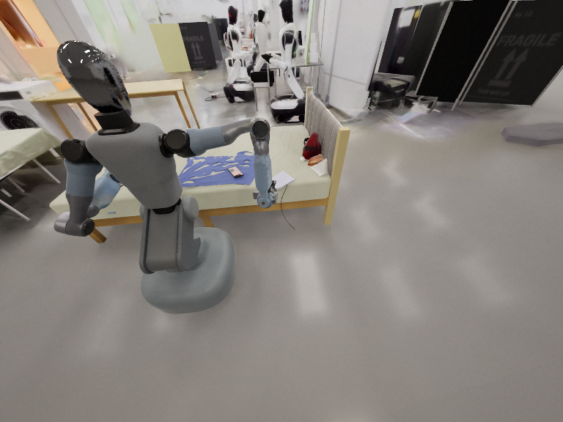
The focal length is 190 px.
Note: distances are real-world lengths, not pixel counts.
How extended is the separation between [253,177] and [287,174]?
26.7 cm

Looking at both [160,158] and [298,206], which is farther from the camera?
[298,206]

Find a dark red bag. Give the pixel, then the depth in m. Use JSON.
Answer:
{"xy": [311, 143], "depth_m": 1.640}

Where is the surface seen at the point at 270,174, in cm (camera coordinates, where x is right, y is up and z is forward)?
(-5.6, 18.0, 95.2)

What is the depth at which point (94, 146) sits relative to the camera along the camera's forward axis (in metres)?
0.721

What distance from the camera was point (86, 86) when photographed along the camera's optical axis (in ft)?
2.055

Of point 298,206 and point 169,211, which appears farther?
point 298,206

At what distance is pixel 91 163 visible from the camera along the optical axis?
0.844m

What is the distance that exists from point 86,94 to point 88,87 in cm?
2.9

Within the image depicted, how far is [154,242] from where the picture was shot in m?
0.987

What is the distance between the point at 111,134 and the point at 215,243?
2.638ft

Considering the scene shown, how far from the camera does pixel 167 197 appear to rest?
37.13 inches

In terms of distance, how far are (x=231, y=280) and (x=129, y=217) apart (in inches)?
37.78

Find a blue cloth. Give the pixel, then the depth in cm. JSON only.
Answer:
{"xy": [217, 178], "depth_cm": 148.8}

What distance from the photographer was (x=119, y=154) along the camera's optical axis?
74.3 centimetres

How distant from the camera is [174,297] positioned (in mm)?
1078

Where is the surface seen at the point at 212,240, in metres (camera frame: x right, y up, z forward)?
(-0.481, -0.206, 1.333)

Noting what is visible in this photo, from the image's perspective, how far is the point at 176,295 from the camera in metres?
1.080

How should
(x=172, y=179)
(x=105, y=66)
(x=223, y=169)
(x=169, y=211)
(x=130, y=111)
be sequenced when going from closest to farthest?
1. (x=105, y=66)
2. (x=130, y=111)
3. (x=172, y=179)
4. (x=169, y=211)
5. (x=223, y=169)
